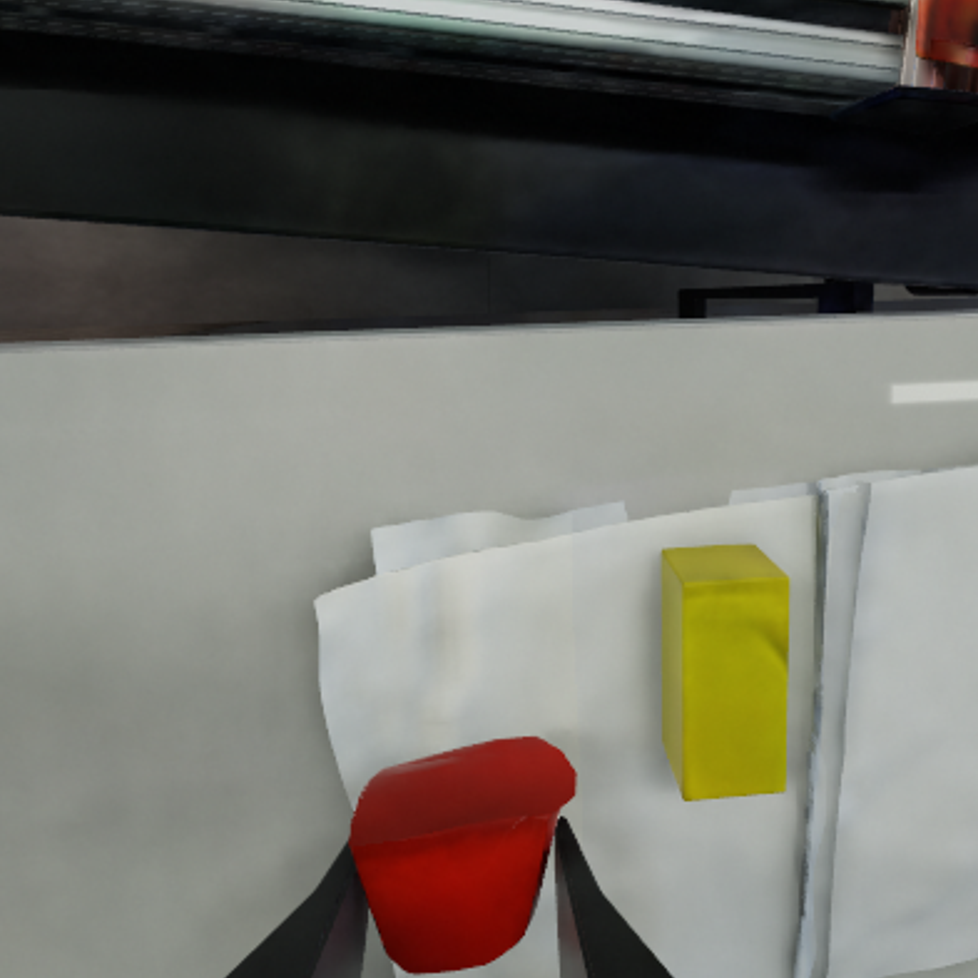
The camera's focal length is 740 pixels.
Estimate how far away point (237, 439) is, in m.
0.208
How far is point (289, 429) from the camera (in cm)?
20.9
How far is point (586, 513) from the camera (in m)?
0.219
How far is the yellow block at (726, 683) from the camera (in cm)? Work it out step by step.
True span ≈ 6.8 cm
Endpoints: (726, 544), (726, 798)
Apparent span = 798 - 544 = 254 px
Distance = focal length · true span / apparent span = 740 · 6.8 / 254 = 19.8 cm
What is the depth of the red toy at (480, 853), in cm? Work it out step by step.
True span ≈ 4.3 cm
Endpoints: (361, 884), (554, 835)
Apparent span = √((554 - 361)² + (884 - 835)²) = 199 px
Distance = focal length · true span / apparent span = 740 · 4.3 / 199 = 16.0 cm
